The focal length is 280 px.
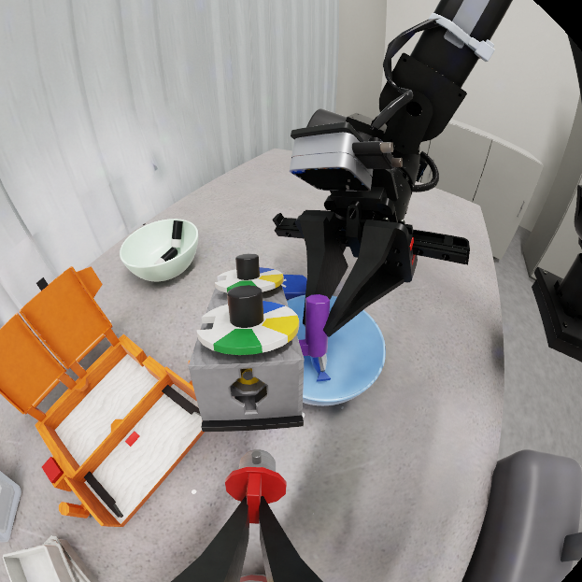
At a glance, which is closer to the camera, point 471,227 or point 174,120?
point 174,120

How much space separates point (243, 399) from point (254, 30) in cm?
93.1

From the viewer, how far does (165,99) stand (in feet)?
1.487

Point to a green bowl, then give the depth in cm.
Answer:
[141,247], 42.0 cm

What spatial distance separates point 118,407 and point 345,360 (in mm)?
261

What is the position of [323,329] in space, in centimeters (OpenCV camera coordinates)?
(2.1, 2.5, 18.0)

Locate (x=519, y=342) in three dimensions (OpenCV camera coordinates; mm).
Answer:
(1354, 275, 1243)

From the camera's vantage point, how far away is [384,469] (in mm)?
225

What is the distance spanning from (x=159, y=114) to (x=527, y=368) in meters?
1.880

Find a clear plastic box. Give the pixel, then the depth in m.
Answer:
(11, 493), 0.129 m

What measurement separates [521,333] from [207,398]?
187.5 cm

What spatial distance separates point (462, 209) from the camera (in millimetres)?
643

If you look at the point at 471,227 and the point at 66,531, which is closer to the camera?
the point at 66,531

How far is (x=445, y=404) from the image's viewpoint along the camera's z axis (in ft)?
0.899

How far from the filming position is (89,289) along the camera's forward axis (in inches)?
9.27

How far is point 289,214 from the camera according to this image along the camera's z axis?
546 millimetres

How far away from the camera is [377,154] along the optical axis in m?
0.136

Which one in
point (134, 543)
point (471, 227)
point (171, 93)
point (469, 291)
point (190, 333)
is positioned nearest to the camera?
point (134, 543)

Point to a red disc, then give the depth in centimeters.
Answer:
(252, 472), 9.3 centimeters

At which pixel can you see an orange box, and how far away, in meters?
(138,437), 0.222 meters

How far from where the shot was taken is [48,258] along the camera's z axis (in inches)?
14.06
